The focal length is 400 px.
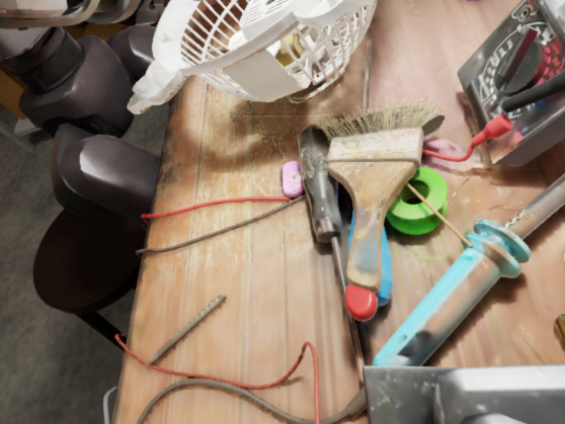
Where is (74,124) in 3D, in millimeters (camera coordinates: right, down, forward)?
(-282, -117, 544)

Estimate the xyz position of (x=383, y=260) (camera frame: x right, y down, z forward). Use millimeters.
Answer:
(68, 33, 266)

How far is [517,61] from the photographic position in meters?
0.269

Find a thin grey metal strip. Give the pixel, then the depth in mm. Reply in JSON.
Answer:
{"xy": [218, 300], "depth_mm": 318}

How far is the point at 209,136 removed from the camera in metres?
0.436

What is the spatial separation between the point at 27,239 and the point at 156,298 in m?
1.552

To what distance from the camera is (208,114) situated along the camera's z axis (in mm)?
456

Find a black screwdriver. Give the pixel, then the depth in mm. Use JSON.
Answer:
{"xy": [324, 212], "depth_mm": 303}

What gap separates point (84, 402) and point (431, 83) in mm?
1235

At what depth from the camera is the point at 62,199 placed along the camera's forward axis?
54.6 cm

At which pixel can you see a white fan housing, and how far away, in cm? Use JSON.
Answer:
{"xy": [255, 61], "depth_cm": 32.0}

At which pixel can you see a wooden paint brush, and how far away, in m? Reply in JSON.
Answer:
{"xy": [385, 158], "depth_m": 0.292}

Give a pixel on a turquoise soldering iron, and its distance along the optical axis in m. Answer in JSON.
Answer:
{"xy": [490, 243], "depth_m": 0.233}

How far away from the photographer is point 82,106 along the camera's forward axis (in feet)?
1.703

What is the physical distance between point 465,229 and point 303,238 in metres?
0.123

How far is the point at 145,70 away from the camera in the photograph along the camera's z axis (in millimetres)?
625

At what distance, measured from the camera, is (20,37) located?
1.430 ft

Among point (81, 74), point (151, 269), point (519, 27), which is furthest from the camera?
point (81, 74)

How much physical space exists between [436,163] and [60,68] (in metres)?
0.470

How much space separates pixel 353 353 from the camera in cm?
26.6

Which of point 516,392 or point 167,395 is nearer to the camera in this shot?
point 516,392

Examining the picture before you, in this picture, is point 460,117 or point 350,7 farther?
point 460,117
